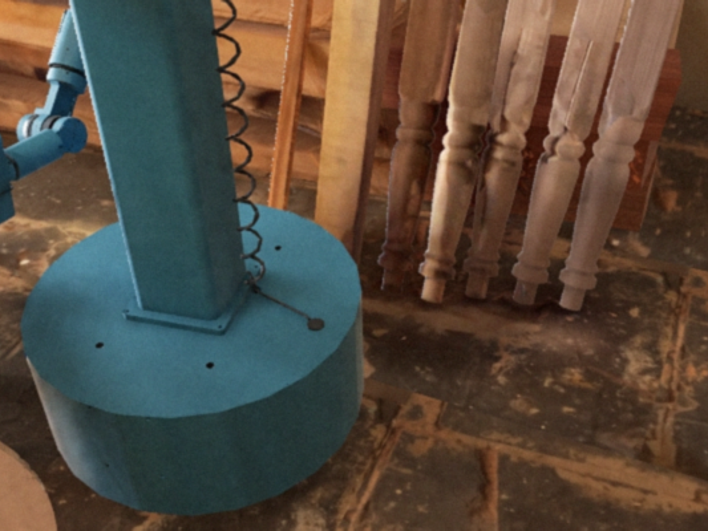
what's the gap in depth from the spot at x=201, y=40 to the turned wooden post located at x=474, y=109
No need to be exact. ~0.6 meters
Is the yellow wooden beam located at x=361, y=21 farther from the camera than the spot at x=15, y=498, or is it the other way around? The yellow wooden beam located at x=361, y=21
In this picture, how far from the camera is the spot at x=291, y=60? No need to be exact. ~1.9 meters
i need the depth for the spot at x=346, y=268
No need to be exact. ~1.5 meters
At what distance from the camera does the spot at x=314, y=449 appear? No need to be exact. ~1.4 meters
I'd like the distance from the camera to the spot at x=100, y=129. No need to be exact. ~1.3 meters
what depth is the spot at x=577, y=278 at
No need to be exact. ~1.8 meters
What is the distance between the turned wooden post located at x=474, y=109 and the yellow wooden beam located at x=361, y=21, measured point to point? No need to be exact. ~0.3 meters
